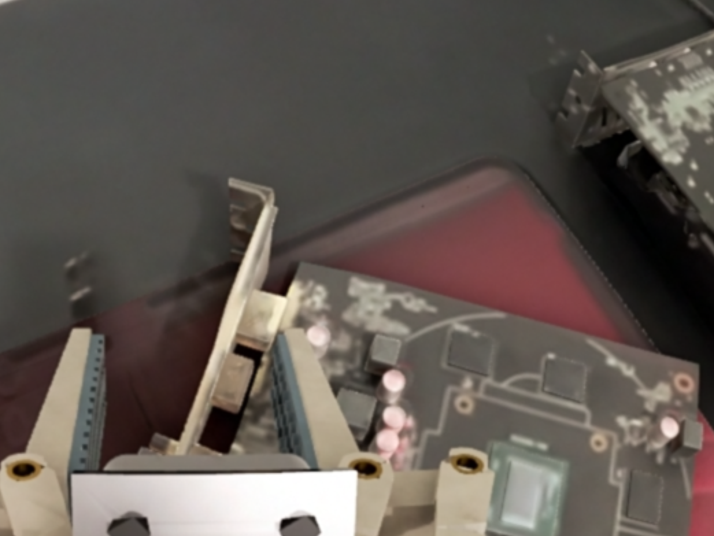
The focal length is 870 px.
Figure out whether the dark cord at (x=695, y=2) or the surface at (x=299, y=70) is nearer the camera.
surface at (x=299, y=70)

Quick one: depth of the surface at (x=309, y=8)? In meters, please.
0.339

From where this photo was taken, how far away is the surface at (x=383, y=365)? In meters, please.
0.244

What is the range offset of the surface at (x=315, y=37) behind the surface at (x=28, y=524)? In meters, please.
0.207

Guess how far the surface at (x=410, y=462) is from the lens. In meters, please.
0.238

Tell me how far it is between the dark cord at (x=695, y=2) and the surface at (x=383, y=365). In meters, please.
0.262

